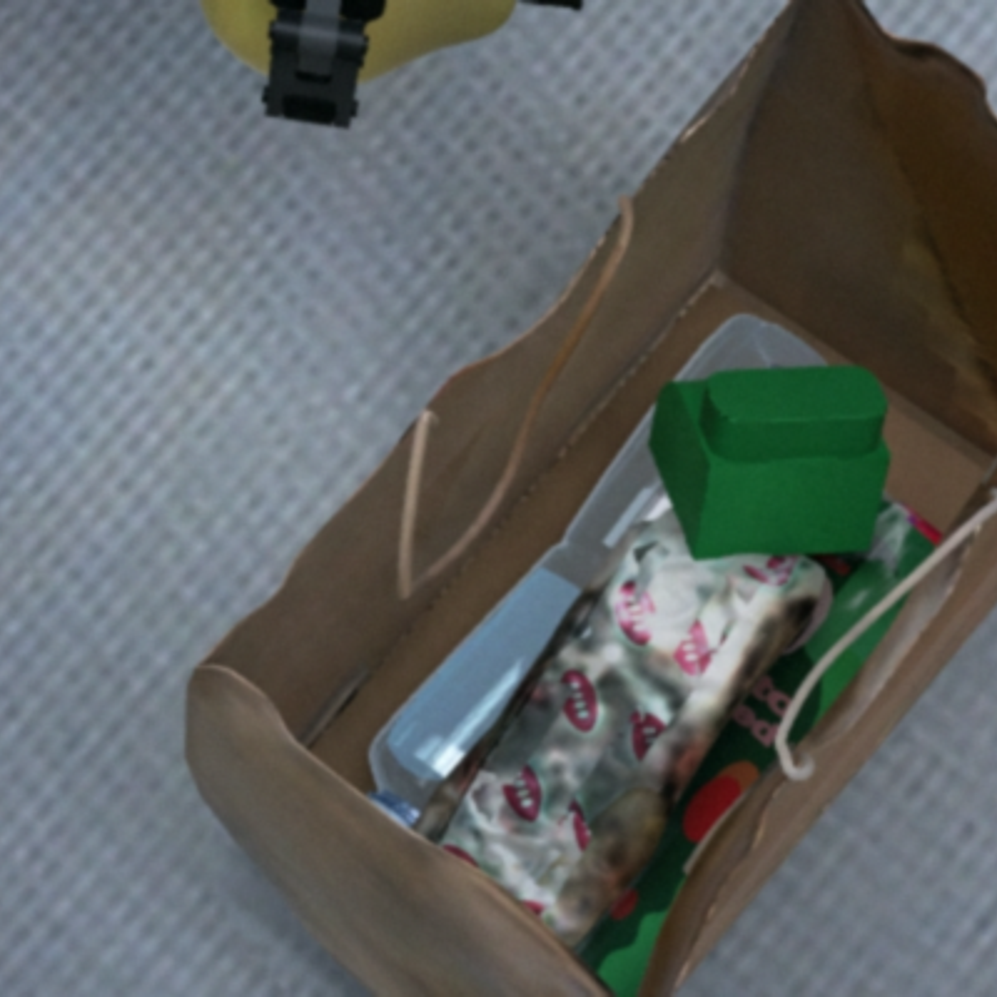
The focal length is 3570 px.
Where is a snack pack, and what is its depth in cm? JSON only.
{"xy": [651, 619], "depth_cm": 117.5}
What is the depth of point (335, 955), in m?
1.21
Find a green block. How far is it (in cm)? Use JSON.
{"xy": [739, 472], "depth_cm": 115.3}
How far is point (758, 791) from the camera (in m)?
1.01
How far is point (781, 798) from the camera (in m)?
1.06
